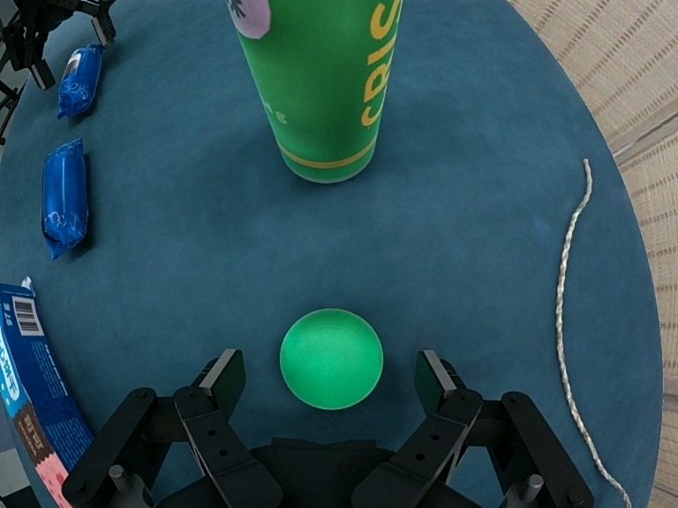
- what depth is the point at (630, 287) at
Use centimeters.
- approx. 17.4 cm
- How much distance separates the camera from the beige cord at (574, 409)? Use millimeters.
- approx. 155 mm
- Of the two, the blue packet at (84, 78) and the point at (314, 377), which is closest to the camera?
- the point at (314, 377)
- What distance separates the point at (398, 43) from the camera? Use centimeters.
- approx. 21.5 cm
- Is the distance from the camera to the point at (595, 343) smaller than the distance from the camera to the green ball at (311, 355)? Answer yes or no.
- no
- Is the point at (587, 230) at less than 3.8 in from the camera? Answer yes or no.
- no
